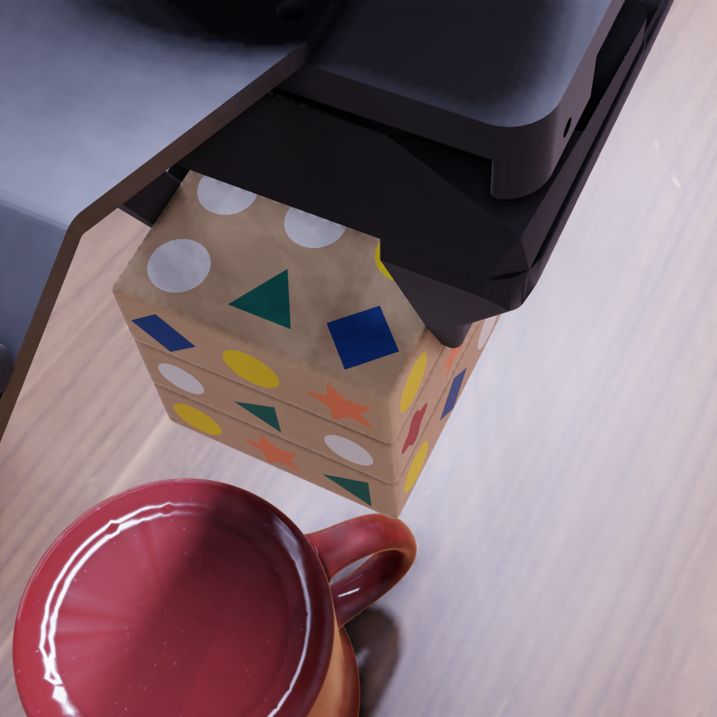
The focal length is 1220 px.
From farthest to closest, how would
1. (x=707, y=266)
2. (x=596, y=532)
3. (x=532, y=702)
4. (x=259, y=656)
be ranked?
(x=707, y=266) → (x=596, y=532) → (x=532, y=702) → (x=259, y=656)

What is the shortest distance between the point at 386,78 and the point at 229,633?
204 millimetres

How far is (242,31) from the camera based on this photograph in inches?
5.26

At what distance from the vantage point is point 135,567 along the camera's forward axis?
317 millimetres

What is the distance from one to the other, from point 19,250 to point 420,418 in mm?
125

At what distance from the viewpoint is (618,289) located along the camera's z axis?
440mm

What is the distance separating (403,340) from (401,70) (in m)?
0.085

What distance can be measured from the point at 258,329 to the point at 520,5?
93 mm

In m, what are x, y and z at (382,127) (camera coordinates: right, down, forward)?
(0.003, -0.028, 0.147)

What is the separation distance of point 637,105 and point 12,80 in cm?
38.2

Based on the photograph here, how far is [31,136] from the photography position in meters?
0.128

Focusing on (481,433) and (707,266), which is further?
(707,266)

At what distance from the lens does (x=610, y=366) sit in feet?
1.395

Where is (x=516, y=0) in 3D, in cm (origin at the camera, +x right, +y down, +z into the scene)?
(1.8, -4.0, 13.7)

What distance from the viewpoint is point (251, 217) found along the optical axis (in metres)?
0.228

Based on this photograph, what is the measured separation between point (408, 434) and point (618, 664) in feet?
0.588

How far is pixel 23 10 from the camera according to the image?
5.40 inches

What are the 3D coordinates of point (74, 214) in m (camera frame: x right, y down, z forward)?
(-0.029, -0.015, 0.123)

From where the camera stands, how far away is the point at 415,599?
1.279ft

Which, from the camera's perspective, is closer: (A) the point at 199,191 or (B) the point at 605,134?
(B) the point at 605,134

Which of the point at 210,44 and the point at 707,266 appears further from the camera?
the point at 707,266

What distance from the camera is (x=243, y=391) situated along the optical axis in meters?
0.235

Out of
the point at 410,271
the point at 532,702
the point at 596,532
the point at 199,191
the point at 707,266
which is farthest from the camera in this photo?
the point at 707,266
